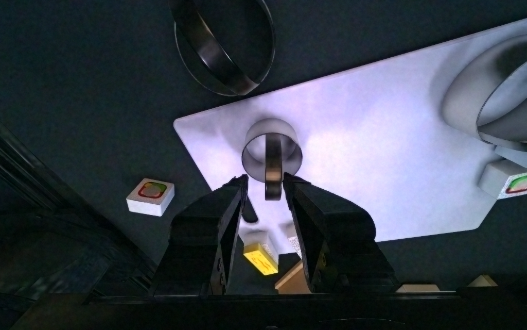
### How far sideways must you move the gripper to be aligned with the rice block @ (x=262, y=240)?
2 mm left

### fingertips to the white sushi slice @ (x=139, y=200) under 100 mm?
[A] No [B] Yes
[A]

### how far is the large biscuit cutter @ (x=478, y=72) off the gripper centerline, left or right?
[A] 160 mm right [B] 160 mm left
[A]

### L/R offset to pixel (x=208, y=8) from the tips?
[A] 42 mm right [B] 42 mm left
[B]

### How far does the hand need to go straight ahead to be even with the rice block @ (x=262, y=240)?
[A] 44 mm [B] 97 mm [C] 145 mm [D] 65 mm
[A]

